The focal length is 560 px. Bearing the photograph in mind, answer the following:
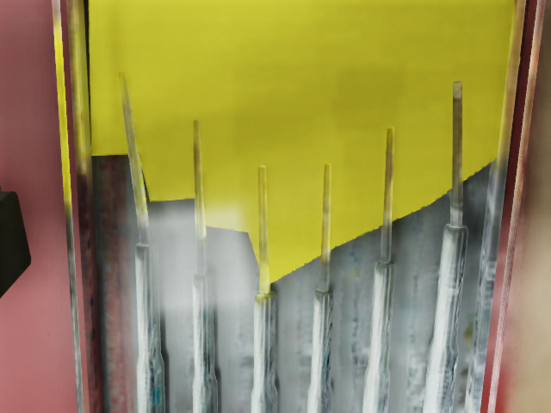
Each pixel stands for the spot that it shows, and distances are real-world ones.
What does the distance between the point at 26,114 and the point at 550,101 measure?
0.313 feet

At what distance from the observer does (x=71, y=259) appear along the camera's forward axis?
88 mm

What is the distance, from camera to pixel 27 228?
10.6 centimetres

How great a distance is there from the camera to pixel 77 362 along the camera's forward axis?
0.091 meters

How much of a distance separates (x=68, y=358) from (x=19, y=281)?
0.018 meters

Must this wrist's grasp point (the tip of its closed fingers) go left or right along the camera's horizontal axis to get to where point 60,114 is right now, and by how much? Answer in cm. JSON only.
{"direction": "left", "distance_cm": 3.5}

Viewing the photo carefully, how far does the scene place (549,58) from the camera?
0.099m

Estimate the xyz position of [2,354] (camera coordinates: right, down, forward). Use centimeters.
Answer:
(-5.5, 2.9, 11.1)

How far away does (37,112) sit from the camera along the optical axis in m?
0.102

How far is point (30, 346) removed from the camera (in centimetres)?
11.0

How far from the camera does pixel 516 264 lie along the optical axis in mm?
106

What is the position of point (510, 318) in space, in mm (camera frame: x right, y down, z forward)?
(46, 22, 108)

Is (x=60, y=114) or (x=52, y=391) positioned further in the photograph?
(x=52, y=391)

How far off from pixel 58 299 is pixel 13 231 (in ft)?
0.103

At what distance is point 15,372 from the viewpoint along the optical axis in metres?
0.112

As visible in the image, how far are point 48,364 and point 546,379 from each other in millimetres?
99

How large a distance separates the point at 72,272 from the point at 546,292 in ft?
0.284

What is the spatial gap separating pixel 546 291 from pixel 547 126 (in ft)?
0.104

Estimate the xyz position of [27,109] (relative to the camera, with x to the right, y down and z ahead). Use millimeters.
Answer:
(-46, -18, 102)

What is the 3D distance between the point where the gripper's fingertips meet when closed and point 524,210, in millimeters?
48

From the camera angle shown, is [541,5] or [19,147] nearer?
[541,5]

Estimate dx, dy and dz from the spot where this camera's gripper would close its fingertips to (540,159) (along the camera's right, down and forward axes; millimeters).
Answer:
(46, -11, 18)

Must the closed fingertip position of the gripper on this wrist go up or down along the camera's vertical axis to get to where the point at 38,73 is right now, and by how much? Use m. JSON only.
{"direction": "up", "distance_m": 0.027}

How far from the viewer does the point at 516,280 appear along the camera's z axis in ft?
0.350

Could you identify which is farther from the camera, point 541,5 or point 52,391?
point 52,391
